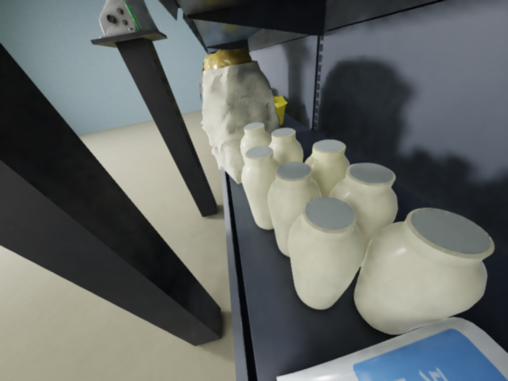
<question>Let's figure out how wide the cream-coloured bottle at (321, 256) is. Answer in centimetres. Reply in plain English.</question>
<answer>The cream-coloured bottle at (321, 256): about 6.3 cm.</answer>
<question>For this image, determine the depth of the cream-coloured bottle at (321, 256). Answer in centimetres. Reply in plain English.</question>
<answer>13.5 cm or so.</answer>
